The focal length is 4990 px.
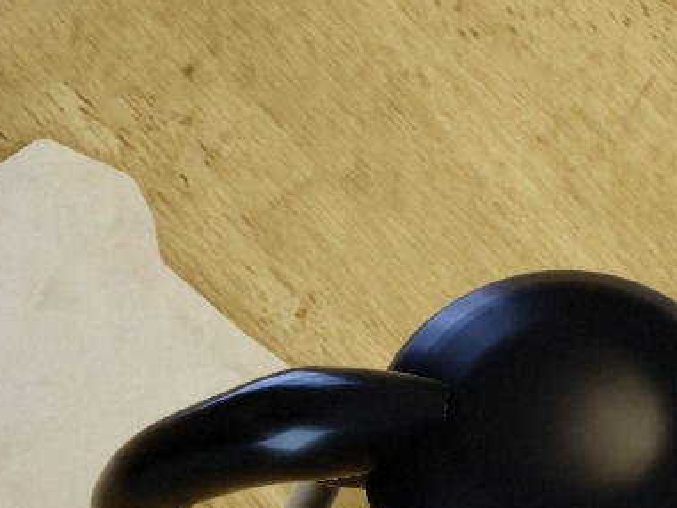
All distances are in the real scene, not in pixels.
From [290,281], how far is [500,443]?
0.287 meters

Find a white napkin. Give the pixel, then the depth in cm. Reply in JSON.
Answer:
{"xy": [63, 322], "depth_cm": 162.7}

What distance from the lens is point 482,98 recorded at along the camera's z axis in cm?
166.8

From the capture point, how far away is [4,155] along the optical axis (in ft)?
5.446

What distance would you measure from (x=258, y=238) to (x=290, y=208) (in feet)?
0.050

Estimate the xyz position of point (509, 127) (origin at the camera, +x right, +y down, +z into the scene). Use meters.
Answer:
(0.057, -0.042, 1.663)

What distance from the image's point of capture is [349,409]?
1371 mm

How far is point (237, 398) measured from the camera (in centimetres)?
139.3

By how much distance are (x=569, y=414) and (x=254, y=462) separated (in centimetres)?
9.1

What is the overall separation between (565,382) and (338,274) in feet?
0.920

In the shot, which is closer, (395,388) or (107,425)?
(395,388)

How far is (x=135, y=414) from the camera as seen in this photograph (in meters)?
1.609

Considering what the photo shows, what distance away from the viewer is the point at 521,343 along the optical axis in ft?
4.510

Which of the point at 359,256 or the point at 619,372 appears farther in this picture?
the point at 359,256

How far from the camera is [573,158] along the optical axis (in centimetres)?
165.7

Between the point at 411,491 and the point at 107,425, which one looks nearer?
the point at 411,491

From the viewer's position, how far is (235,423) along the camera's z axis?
1389mm

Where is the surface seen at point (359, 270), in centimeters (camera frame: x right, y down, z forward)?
(0.7, 0.6, 163.9)
